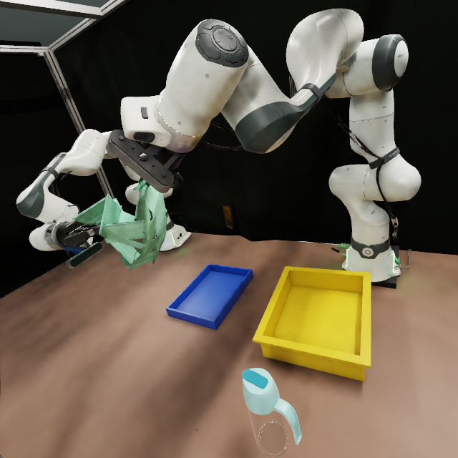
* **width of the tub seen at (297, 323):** 0.286 metres.
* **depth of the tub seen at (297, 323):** 0.836 metres.
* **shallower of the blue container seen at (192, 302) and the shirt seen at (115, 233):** The shirt.
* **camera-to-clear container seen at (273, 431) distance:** 0.499 metres.
